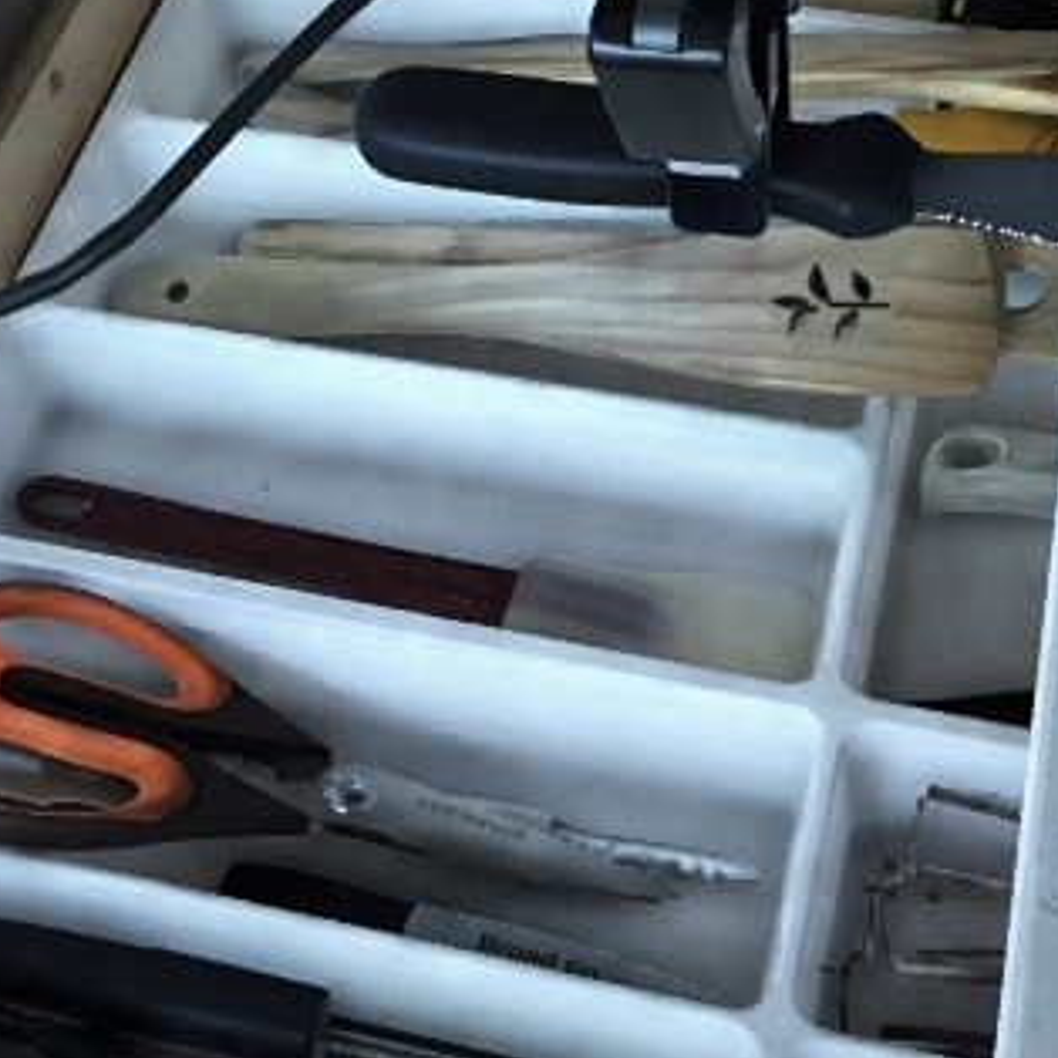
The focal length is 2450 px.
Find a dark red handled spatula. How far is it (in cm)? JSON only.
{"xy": [699, 608], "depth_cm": 72.2}
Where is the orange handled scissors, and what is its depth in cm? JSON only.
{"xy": [146, 729], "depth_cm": 67.3}
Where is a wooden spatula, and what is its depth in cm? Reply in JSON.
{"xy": [702, 281], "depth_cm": 75.9}
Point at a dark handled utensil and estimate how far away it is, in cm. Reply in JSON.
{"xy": [15, 961], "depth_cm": 63.9}
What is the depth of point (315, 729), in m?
0.71
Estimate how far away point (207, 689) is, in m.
0.68
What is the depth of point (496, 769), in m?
0.69
